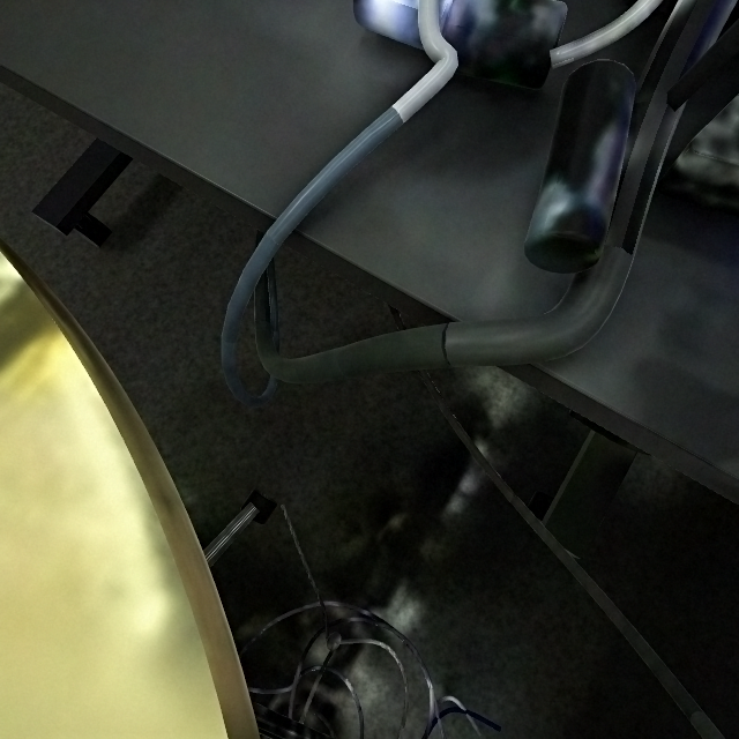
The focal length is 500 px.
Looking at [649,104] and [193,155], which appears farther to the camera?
[193,155]

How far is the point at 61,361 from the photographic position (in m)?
0.178

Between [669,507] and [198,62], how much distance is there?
901 millimetres

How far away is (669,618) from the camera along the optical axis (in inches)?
30.16

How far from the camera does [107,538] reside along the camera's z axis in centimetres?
16.0

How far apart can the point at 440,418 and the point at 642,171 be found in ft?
2.505

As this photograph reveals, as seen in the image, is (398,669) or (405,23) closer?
(405,23)

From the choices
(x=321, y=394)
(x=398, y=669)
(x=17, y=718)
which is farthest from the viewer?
(x=321, y=394)

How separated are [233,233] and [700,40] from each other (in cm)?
96.8

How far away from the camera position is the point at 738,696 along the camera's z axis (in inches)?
28.85

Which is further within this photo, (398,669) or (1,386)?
(398,669)

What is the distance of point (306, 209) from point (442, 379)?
2.484ft

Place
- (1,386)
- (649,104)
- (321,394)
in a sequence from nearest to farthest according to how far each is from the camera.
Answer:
(649,104) < (1,386) < (321,394)

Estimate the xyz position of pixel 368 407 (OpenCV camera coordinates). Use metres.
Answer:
(-0.001, 0.067, 0.886)

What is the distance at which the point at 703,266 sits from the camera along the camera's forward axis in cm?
14.8

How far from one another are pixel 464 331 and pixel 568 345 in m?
0.027

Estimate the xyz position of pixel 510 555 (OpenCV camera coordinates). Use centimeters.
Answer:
(23.0, 30.3, 80.5)

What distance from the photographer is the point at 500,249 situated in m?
0.154

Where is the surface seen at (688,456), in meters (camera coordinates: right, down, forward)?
(0.088, 0.024, 0.136)

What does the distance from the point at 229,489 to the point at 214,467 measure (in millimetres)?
48

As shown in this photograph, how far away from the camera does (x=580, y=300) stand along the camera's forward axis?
0.130 meters

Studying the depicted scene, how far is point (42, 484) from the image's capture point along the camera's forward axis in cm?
16.6

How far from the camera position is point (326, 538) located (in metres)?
0.831
